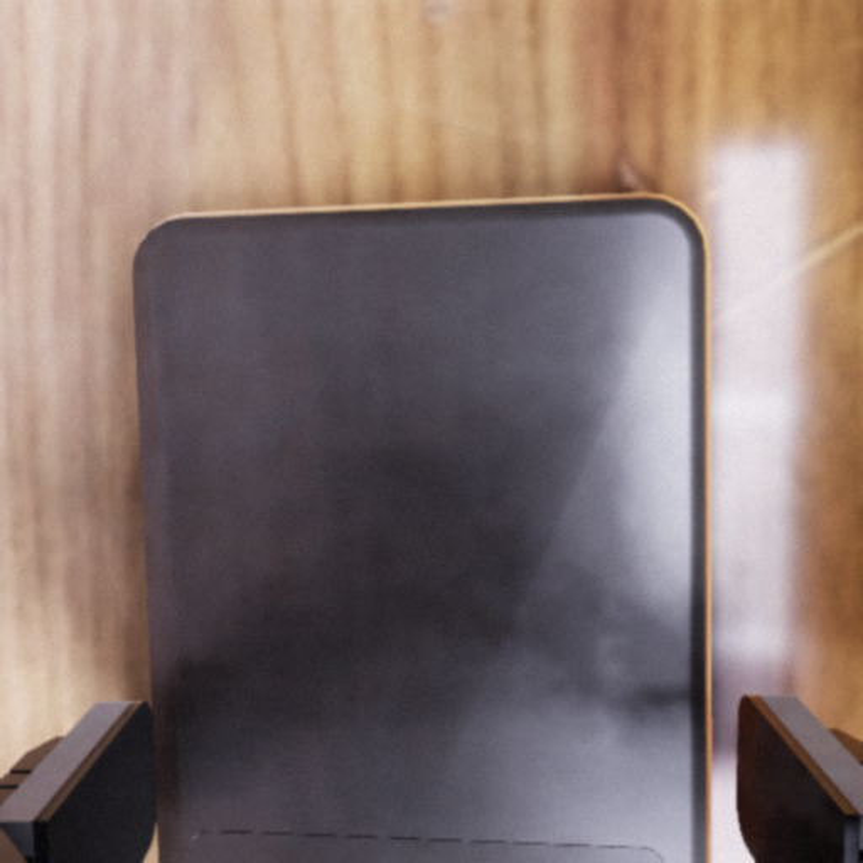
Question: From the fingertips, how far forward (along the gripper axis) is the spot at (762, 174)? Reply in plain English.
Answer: In the gripper's forward direction, the gap from the tips to the spot at (762, 174) measures 0.008m.

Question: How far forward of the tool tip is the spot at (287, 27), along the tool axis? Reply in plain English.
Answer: The approach depth from the fingertips to the spot at (287, 27) is about 0.017m.

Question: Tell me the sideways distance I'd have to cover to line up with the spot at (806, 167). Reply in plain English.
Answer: The left-right offset of the spot at (806, 167) with respect to the end effector is 0.054m right.

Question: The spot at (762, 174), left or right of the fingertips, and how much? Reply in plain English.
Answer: To be in line with the spot at (762, 174), the fingertips should slide 0.048m right.

